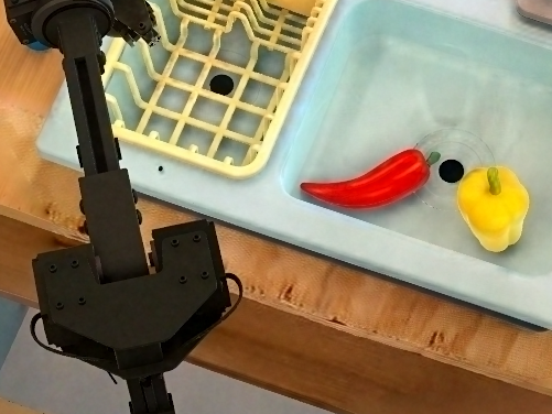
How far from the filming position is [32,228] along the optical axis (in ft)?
5.861

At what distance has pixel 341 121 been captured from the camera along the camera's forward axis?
1.768 metres

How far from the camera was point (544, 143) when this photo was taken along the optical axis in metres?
1.754

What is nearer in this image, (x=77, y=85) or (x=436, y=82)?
(x=77, y=85)

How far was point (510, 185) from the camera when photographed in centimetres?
167.4

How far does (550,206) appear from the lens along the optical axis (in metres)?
1.733

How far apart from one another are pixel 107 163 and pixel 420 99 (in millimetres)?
422

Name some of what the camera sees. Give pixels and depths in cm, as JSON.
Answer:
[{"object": "red chili pepper", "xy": [401, 173], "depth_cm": 171.9}, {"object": "yellow bell pepper", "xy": [495, 226], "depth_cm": 166.7}]

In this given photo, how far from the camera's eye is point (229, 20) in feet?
5.767

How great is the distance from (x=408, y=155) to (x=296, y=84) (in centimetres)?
9.2

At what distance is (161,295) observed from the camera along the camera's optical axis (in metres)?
1.340

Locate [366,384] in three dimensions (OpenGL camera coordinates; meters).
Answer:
(0.062, -0.122, -1.724)

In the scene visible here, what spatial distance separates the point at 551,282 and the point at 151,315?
39.8cm

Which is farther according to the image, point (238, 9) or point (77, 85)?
point (238, 9)

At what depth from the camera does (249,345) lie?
5.712ft

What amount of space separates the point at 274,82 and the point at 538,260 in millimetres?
225

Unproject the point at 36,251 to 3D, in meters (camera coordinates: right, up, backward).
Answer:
(-0.169, -0.032, -1.779)

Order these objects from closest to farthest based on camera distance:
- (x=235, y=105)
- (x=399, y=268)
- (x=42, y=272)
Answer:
1. (x=42, y=272)
2. (x=399, y=268)
3. (x=235, y=105)
